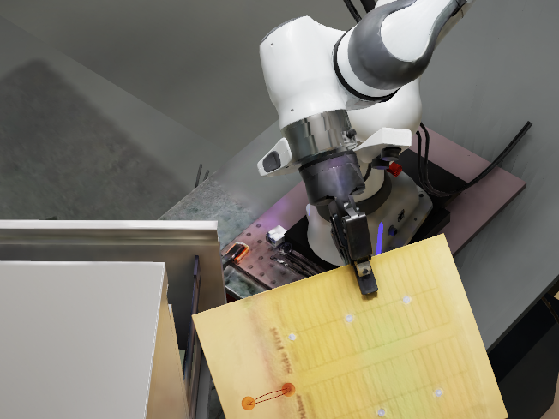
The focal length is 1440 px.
**Question:** Assess if the spot at pixel <201, 197> is at a larger distance from the camera than the spot at pixel <37, 294>.
**Answer:** Yep

**Question:** Which is closer to where the photo was taken from, the spot at pixel <60, 211> or the spot at pixel <507, 50>? Answer in a sentence.
**Answer:** The spot at pixel <507, 50> is nearer.

**Question:** the depth at the spot at pixel <253, 238>? Answer in a sentence.
**Answer:** It's roughly 2.44 m from the lens.

**Question:** Find the distance between the spot at pixel <213, 181> and the camera. Answer in a sentence.
**Answer:** It's 2.55 m away.

**Question:** does the camera sit more than 5.9 m from the spot at pixel <264, 219>
**Answer:** Nope

